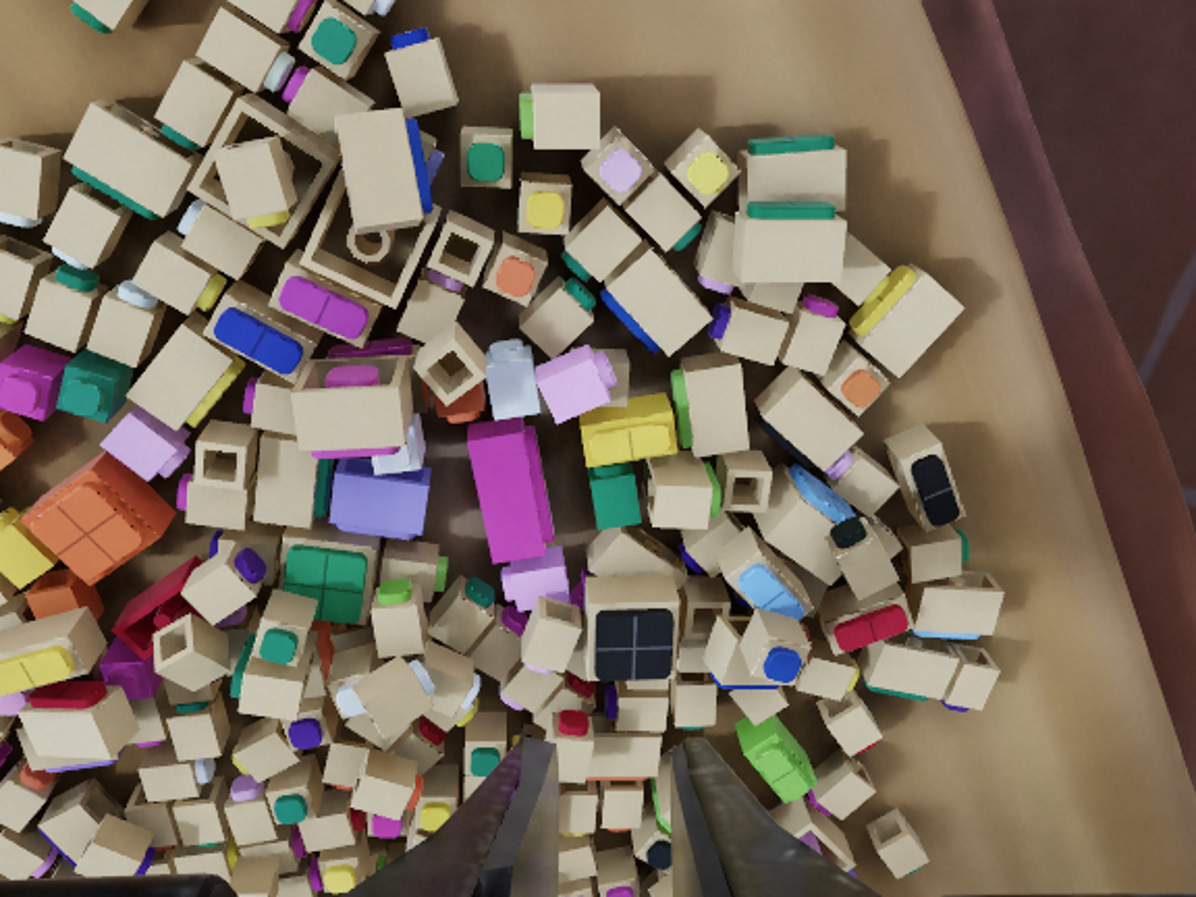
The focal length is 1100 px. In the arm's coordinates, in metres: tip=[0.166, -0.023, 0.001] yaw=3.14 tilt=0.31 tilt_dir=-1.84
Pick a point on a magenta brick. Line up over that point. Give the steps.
Magenta brick: pixel (507, 439)
Going straight down, the gripper lands at: (578, 506)
Offset right in the image: about -0.012 m
Offset up in the image: about 0.017 m
Image right, in the arm's axes = (cos(yaw), sin(yaw)) = (cos(3.14), sin(3.14)) = (-1.000, 0.002)
Image up, in the arm's axes = (-sin(yaw), cos(yaw)) = (-0.002, -1.000)
Move = offset right * image right + offset up * image up = -0.012 * (-1.000, 0.002) + 0.017 * (-0.002, -1.000) = (0.012, -0.017) m
Goal = tip + move = (0.166, -0.023) + (0.012, -0.017) = (0.178, -0.040) m
Length of the move = sqrt(0.012^2 + (-0.017)^2) = 0.021 m
Lined up to begin with (within 0.02 m)? 0.021 >= 0.02, so no
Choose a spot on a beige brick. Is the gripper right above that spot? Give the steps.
Beige brick: pixel (758, 246)
Going straight down, the gripper lands at: (578, 506)
Offset right in the image: about 0.027 m
Offset up in the image: about 0.051 m
Image right, in the arm's axes = (cos(yaw), sin(yaw)) = (cos(3.14), sin(3.14)) = (-1.000, 0.002)
Image up, in the arm's axes = (-sin(yaw), cos(yaw)) = (-0.002, -1.000)
Move = offset right * image right + offset up * image up = 0.027 * (-1.000, 0.002) + 0.051 * (-0.002, -1.000) = (-0.027, -0.051) m
Goal = tip + move = (0.166, -0.023) + (-0.027, -0.051) = (0.139, -0.074) m
Length of the move = sqrt((-0.027)^2 + (-0.051)^2) = 0.058 m
Lined up (within 0.02 m)? 0.058 >= 0.02, so no
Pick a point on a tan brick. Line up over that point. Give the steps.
Tan brick: pixel (420, 52)
Going straight down, the gripper lands at: (578, 506)
Offset right in the image: about -0.022 m
Offset up in the image: about 0.079 m
Image right, in the arm's axes = (cos(yaw), sin(yaw)) = (cos(3.14), sin(3.14)) = (-1.000, 0.002)
Image up, in the arm's axes = (-sin(yaw), cos(yaw)) = (-0.002, -1.000)
Move = offset right * image right + offset up * image up = -0.022 * (-1.000, 0.002) + 0.079 * (-0.002, -1.000) = (0.022, -0.079) m
Goal = tip + move = (0.166, -0.023) + (0.022, -0.079) = (0.188, -0.102) m
Length of the move = sqrt(0.022^2 + (-0.079)^2) = 0.082 m
Lined up to begin with (within 0.02 m)? 0.082 >= 0.02, so no
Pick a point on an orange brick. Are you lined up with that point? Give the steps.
Orange brick: pixel (86, 540)
Going straight down, the gripper lands at: (578, 506)
Offset right in the image: about -0.083 m
Offset up in the image: about 0.003 m
Image right, in the arm's axes = (cos(yaw), sin(yaw)) = (cos(3.14), sin(3.14)) = (-1.000, 0.002)
Image up, in the arm's axes = (-sin(yaw), cos(yaw)) = (-0.002, -1.000)
Move = offset right * image right + offset up * image up = -0.083 * (-1.000, 0.002) + 0.003 * (-0.002, -1.000) = (0.083, -0.003) m
Goal = tip + move = (0.166, -0.023) + (0.083, -0.003) = (0.249, -0.026) m
Length of the move = sqrt(0.083^2 + (-0.003)^2) = 0.083 m
Lined up (within 0.02 m)? 0.083 >= 0.02, so no
